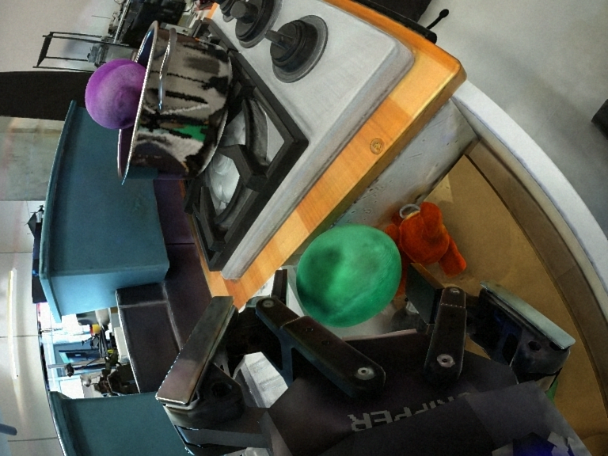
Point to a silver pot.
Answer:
(190, 71)

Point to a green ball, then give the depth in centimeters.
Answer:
(359, 269), 13.4 centimeters

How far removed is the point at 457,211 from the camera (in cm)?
18.2

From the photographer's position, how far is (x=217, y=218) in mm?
199

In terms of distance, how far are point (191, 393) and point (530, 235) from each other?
0.20m

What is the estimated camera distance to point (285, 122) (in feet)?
0.49

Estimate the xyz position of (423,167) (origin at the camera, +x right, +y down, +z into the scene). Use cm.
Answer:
(7.7, -3.9, 16.4)

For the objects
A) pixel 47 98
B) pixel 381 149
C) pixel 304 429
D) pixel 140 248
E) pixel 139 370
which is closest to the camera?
pixel 304 429

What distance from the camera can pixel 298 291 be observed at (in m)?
0.15

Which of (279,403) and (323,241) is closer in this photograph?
(279,403)

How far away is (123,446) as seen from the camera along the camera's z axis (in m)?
0.11

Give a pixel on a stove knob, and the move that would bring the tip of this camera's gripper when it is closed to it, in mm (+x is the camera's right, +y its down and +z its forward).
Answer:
(297, 47), offset (-31, -134, -30)

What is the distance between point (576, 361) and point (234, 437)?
0.21m

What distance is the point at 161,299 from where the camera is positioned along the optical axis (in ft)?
0.77

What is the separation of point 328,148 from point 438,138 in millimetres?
66

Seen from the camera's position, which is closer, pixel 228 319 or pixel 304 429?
pixel 304 429

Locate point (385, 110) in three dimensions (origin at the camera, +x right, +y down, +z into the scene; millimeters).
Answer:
(42, -61, 130)

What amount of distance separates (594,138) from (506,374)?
680mm

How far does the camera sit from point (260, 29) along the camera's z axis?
17.8 cm

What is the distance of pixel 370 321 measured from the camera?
0.21 m
